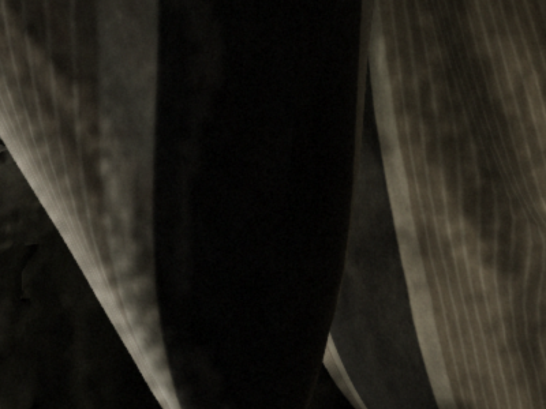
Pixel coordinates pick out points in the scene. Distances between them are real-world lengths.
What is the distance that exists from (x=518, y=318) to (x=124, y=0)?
0.642 feet

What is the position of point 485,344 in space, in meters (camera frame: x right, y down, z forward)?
(0.069, 0.045, 0.307)

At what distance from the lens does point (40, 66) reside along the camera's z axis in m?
0.136

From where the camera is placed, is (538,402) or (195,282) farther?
(538,402)

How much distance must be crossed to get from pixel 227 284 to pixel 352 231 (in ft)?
0.739

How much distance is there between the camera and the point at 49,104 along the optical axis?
0.137m

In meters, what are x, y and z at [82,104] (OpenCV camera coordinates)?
(-0.028, -0.015, 0.132)

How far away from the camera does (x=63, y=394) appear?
507 mm

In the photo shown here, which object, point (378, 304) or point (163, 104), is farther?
point (378, 304)

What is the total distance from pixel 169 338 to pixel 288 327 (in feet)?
0.065

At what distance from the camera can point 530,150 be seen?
245mm

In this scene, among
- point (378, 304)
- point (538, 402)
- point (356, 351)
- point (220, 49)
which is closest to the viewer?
point (220, 49)

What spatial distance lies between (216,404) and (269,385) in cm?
1.1

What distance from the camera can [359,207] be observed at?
340mm

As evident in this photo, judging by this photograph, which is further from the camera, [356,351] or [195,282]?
[356,351]

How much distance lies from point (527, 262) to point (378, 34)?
0.084m

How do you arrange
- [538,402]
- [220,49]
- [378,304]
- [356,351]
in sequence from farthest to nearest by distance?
1. [356,351]
2. [378,304]
3. [538,402]
4. [220,49]

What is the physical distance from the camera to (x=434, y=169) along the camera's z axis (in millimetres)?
290

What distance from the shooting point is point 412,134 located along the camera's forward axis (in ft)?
0.959

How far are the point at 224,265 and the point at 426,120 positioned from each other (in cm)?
17.2

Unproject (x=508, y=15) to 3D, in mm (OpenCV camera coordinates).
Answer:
(59, -48, 230)

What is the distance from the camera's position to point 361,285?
0.363 metres

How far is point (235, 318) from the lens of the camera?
5.15 inches
